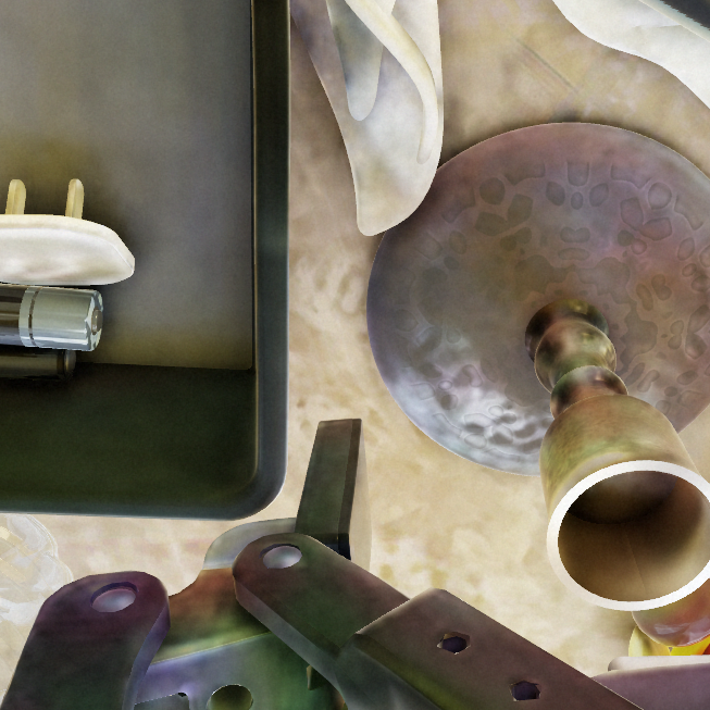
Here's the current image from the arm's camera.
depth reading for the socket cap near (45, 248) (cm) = 21
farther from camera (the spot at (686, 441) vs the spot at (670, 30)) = spot at (686, 441)
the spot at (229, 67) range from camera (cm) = 21
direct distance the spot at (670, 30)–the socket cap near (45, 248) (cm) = 14
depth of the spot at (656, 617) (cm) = 25
